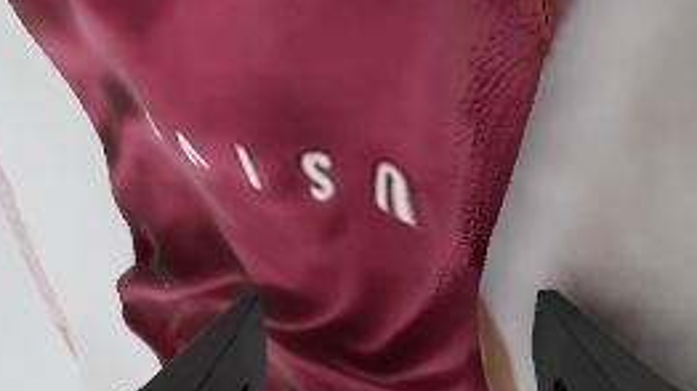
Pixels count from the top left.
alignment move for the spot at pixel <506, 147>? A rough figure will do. Translate 1 inch right and 1 inch up.
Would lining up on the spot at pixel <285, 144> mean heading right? no
